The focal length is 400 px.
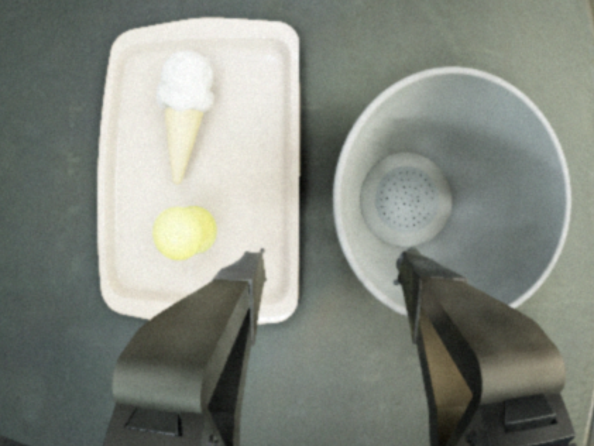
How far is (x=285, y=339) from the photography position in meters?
0.29

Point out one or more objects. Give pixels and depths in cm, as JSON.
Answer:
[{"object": "yellow cylinder", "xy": [181, 230], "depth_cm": 23.5}]

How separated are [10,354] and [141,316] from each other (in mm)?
160

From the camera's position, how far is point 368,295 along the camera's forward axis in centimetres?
28.8

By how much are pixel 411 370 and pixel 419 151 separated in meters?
0.17

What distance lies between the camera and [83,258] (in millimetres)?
289

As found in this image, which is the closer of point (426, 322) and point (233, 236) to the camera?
point (426, 322)

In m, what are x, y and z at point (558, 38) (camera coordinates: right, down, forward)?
(0.231, -0.158, 0.276)

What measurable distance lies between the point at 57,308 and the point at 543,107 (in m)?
0.44

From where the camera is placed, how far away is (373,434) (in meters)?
0.29

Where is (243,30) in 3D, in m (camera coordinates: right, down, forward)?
(-0.041, -0.138, 0.267)

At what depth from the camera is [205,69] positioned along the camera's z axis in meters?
0.25

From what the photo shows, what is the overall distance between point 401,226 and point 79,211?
0.807 ft

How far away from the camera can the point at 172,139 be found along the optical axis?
0.26m

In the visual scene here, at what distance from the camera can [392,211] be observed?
0.28 metres

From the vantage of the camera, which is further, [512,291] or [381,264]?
[381,264]

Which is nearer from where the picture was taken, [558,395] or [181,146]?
[558,395]

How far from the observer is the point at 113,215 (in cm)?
28.3
